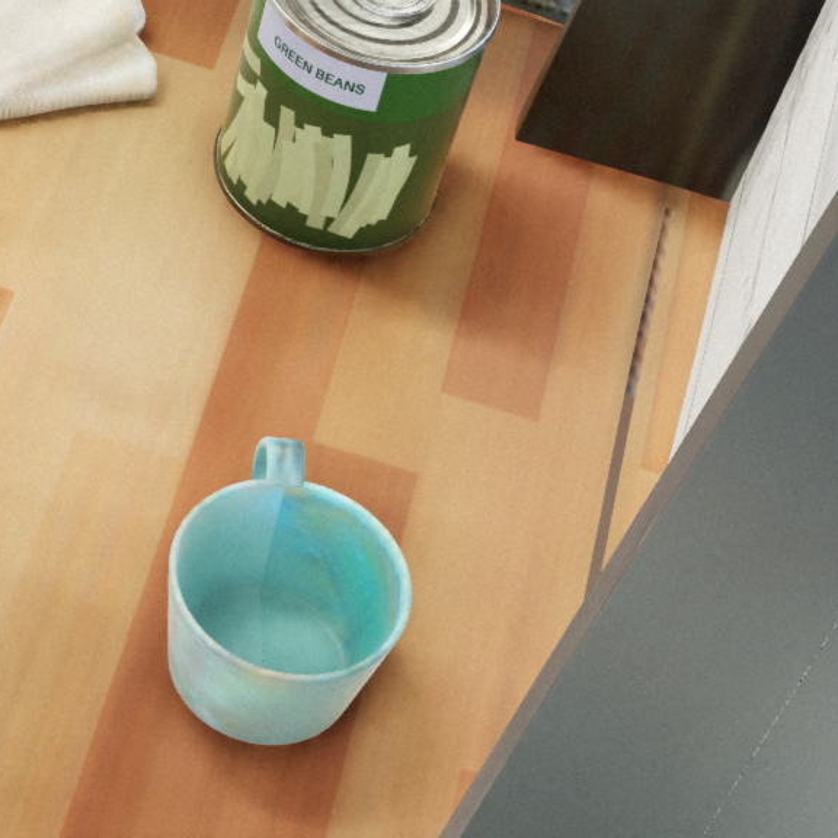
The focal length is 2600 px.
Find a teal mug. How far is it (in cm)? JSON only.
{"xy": [294, 652], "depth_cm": 65.0}
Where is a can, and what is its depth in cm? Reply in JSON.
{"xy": [349, 153], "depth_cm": 71.0}
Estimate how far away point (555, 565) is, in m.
0.689
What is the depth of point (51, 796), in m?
0.613
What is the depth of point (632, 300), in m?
0.757
